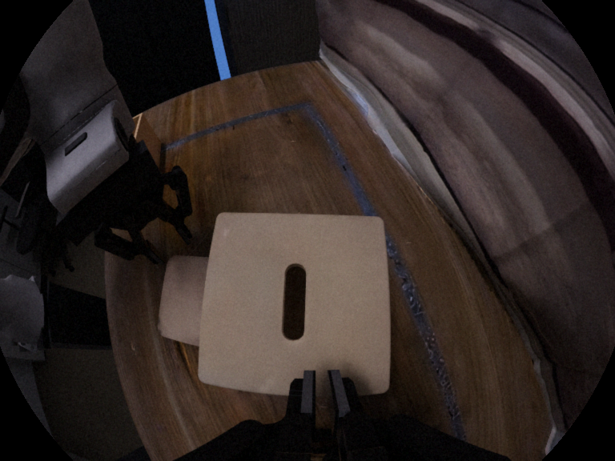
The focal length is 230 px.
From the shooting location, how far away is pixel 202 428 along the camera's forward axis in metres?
0.196

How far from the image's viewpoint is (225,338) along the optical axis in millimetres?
152

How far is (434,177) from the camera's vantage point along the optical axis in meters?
0.299

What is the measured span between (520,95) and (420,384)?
0.372 metres

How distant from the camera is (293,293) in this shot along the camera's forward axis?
0.265 m

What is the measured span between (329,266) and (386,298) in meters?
0.052

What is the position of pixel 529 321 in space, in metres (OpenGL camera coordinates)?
(0.323, -0.132, -0.196)

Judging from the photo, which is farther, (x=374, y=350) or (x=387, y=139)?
(x=387, y=139)

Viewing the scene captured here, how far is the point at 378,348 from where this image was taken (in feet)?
0.489

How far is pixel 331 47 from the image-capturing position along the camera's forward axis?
45.0cm

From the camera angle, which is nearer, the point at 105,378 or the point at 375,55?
the point at 375,55

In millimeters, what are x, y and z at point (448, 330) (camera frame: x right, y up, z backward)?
(194, -138, -250)

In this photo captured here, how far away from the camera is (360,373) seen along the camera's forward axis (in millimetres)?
142

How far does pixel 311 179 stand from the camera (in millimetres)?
342

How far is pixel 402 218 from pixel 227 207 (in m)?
0.261

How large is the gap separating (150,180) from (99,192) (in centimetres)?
4.0
